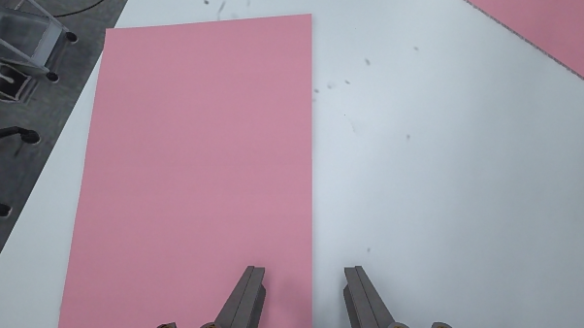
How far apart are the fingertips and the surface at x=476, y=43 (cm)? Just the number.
25.7
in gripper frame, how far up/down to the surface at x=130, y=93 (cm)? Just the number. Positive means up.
+14.0
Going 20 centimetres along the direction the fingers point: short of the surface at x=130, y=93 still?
no
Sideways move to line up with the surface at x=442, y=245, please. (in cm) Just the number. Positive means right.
+11.0
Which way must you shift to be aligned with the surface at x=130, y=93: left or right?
left
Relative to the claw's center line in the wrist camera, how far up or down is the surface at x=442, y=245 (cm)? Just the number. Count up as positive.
+1.6
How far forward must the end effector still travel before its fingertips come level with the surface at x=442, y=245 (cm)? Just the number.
2.1
